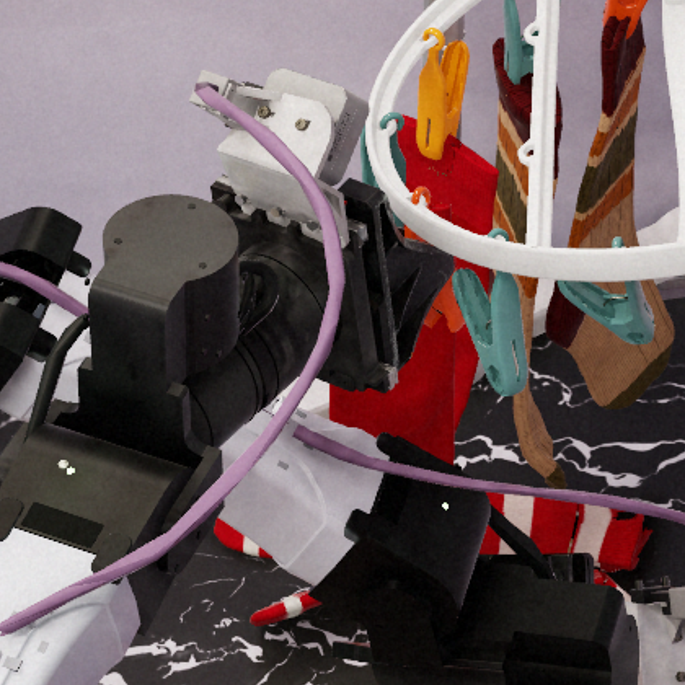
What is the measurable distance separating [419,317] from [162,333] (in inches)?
8.56

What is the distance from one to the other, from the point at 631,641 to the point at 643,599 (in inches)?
2.99

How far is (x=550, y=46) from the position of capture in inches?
72.96

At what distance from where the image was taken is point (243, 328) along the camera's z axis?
5.394ft

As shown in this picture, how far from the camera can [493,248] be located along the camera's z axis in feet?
5.640

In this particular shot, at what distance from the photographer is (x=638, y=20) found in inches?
79.06

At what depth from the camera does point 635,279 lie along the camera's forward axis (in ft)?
5.543

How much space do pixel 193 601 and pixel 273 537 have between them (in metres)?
0.374

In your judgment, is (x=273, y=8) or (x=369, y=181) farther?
(x=273, y=8)

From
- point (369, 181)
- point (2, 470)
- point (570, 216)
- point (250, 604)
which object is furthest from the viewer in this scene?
point (570, 216)

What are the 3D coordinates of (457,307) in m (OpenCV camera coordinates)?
(0.055, -0.017, 1.814)

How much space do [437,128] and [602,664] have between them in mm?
294

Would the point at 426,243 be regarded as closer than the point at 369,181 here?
Yes

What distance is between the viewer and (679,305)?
2325 mm

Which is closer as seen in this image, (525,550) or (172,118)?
(525,550)

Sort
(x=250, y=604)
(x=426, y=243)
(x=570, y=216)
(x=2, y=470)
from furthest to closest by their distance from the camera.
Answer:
(x=570, y=216), (x=250, y=604), (x=426, y=243), (x=2, y=470)

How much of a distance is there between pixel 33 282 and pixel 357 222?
0.169 m

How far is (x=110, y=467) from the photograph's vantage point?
1.600 m

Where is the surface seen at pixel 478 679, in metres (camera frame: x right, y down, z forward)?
(0.066, 0.162, 1.840)

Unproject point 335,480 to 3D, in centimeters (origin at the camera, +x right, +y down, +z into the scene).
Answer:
(-0.3, 6.4, 178.6)

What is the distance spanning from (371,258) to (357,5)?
529 mm

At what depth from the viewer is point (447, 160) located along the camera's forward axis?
1.944 meters

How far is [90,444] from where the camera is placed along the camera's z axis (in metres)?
1.612
